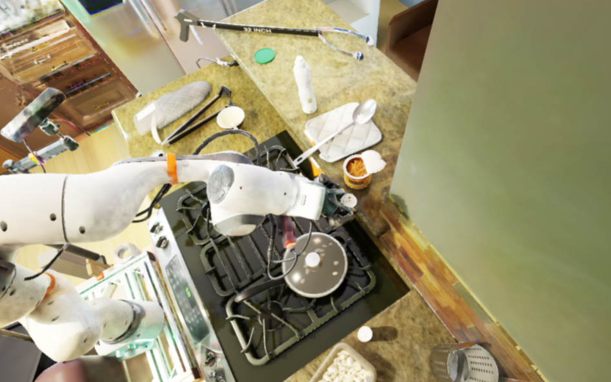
* **the dark frying pan at column 240, row 296 depth estimate:** 84.1 cm
* **nearer to lens (point column 303, row 40 / point column 98, row 369):** Point column 98, row 369
* **less depth (point column 264, row 18 vs the white quilted pot holder at column 340, row 147):** The white quilted pot holder at column 340, row 147
* **point column 146, row 111 z-depth:** 136.7 cm
* **distance from camera to point column 221, row 378:** 84.2 cm
